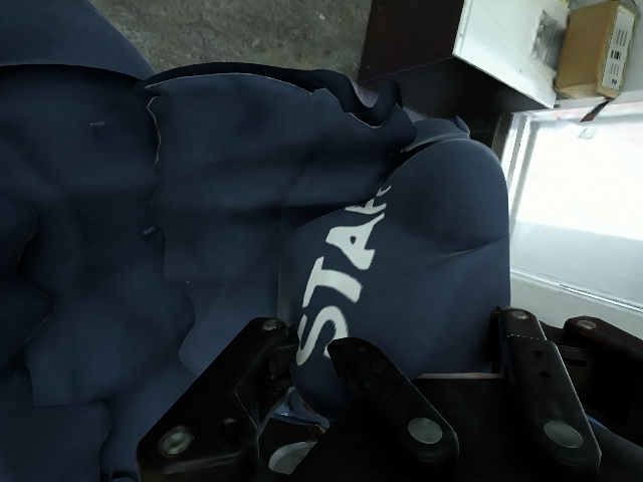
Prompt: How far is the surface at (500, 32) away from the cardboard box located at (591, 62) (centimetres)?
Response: I get 34.8 centimetres.

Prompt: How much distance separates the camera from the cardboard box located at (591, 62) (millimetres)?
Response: Roughly 1078 millimetres.

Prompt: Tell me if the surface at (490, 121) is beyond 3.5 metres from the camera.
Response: No.

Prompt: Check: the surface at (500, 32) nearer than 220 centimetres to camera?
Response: Yes.

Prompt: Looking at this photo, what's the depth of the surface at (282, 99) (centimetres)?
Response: The depth is 15.6 centimetres.

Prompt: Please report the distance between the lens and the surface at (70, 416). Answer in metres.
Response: Close to 0.149 metres.

